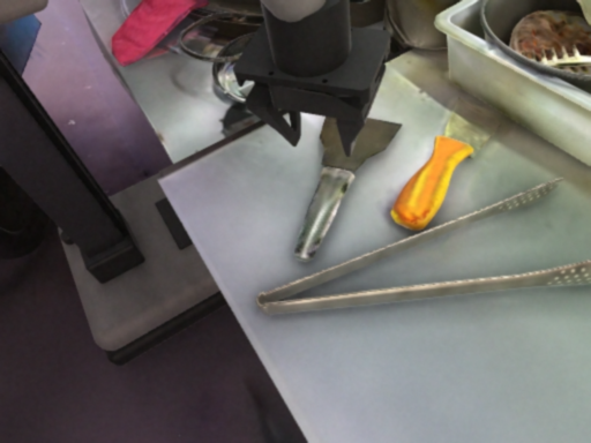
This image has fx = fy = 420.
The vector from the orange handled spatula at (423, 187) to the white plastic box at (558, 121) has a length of 6.5 inches.
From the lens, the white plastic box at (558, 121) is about 17.7 inches away.
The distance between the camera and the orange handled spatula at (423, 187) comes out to 16.9 inches.
